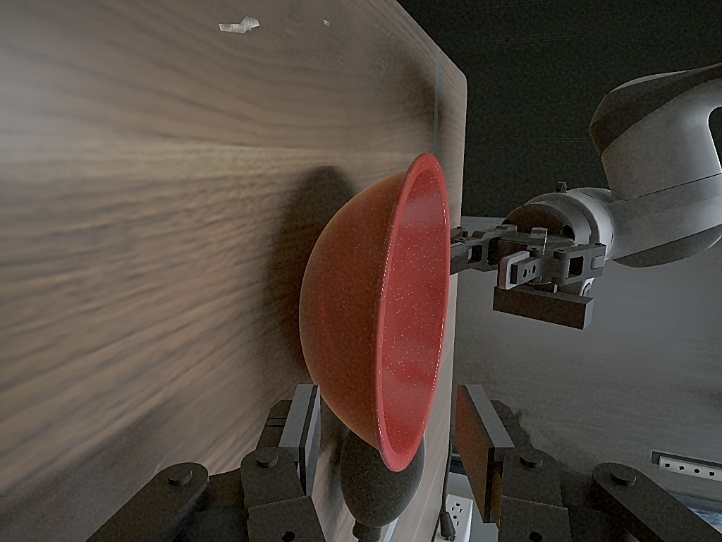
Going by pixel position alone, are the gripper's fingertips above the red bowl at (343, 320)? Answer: No.
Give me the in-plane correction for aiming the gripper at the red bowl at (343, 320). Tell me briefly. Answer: Just 16 mm to the left and 14 mm up.
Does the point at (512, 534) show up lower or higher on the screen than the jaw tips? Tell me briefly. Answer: The point at (512, 534) is lower in the 2D image.
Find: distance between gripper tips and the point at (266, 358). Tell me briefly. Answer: 84 mm from the fingertips.
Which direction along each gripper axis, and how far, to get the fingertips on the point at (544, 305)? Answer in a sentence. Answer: Move the gripper 169 mm to the right, 64 mm down and 318 mm forward.
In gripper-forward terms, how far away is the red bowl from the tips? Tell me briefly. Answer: Still 53 mm.
